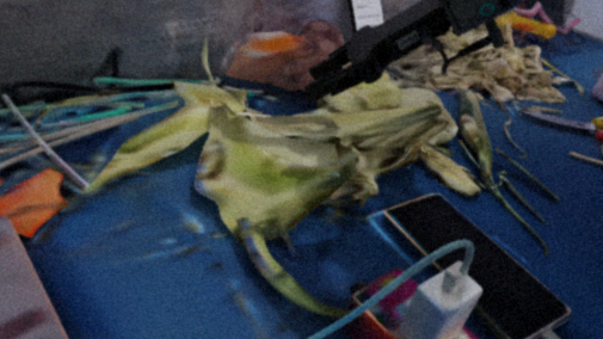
I want to know how far the charging cable at (412,269) is from the camera. A rough figure will do.
25 centimeters
Which one's further back, the spot at (493,62) or the long green rolled husk at (472,116)?
The spot at (493,62)
distance the spot at (106,260) and the charging cable at (412,269)
A rough figure will do.
26 centimeters
